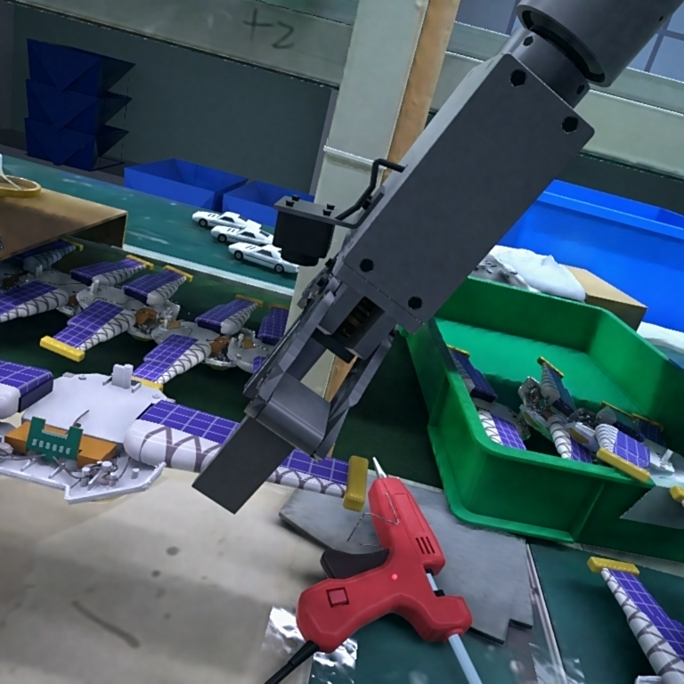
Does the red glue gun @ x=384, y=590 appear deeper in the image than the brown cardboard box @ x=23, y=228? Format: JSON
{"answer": false}
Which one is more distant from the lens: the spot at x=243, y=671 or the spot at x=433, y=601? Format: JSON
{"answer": "spot at x=433, y=601"}
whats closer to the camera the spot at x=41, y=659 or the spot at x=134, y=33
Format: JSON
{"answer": "spot at x=41, y=659"}
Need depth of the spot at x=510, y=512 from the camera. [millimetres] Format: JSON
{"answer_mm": 485}
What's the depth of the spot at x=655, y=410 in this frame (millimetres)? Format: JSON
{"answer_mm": 787}
